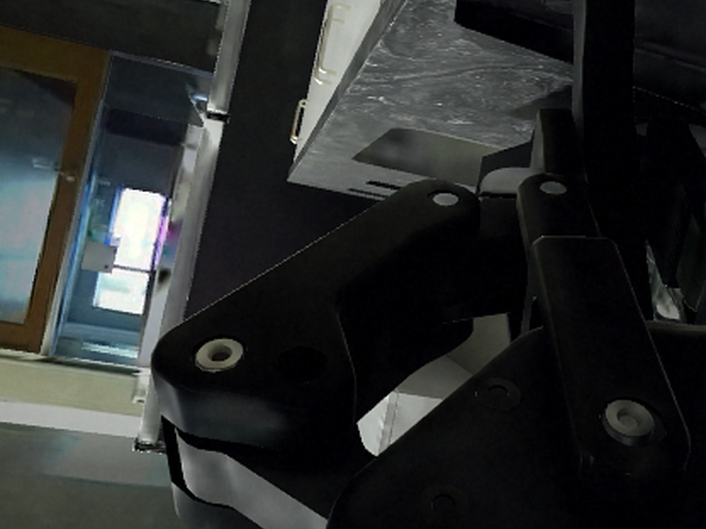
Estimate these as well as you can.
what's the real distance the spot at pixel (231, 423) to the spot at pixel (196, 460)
8 mm
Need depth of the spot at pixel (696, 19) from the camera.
344 mm
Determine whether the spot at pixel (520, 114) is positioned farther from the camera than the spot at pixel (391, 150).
no
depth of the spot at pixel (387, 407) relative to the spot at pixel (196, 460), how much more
1587 mm
